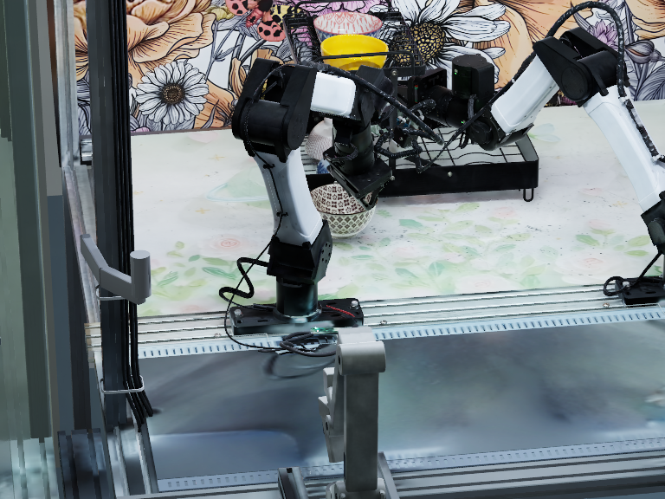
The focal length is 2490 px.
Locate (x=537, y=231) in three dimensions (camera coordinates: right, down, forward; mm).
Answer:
(335, -29, 4072)

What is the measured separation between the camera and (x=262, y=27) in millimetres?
4424

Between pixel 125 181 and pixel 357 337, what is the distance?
19.40 inches

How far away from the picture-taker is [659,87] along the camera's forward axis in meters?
4.599

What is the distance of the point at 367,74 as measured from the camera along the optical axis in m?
3.850

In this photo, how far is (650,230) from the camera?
12.531 ft

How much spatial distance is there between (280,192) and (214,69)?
862 millimetres

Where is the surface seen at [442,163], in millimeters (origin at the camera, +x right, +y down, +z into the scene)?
(190, -149, 4316)

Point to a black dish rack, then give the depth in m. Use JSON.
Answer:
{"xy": [515, 179], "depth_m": 4.148}

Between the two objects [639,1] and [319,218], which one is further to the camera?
[639,1]

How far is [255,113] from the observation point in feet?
11.627

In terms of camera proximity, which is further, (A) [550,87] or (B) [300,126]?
(A) [550,87]

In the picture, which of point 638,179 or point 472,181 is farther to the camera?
point 472,181

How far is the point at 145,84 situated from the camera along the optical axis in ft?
14.565

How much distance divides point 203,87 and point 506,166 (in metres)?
0.633

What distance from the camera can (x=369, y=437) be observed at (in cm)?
304.4

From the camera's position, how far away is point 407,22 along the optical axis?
4.461m

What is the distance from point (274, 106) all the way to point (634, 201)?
34.36 inches
